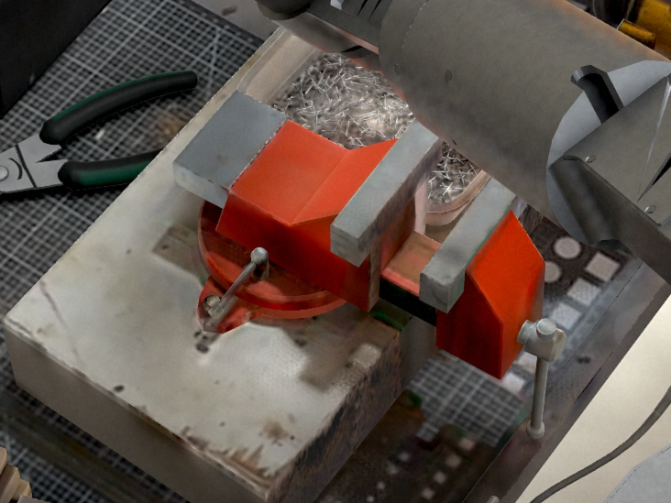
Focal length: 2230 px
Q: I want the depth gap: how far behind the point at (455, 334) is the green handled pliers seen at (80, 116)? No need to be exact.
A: approximately 0.2 meters
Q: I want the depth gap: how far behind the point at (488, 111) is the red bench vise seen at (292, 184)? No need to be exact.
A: approximately 0.4 meters
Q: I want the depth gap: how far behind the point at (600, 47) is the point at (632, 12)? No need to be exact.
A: approximately 0.7 meters
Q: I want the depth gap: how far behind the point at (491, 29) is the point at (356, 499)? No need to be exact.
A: approximately 0.5 meters
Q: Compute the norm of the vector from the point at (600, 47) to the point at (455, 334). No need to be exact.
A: approximately 0.5 meters
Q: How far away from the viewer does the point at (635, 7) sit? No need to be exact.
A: approximately 1.5 meters
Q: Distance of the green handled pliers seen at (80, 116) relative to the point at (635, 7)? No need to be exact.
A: approximately 0.4 meters
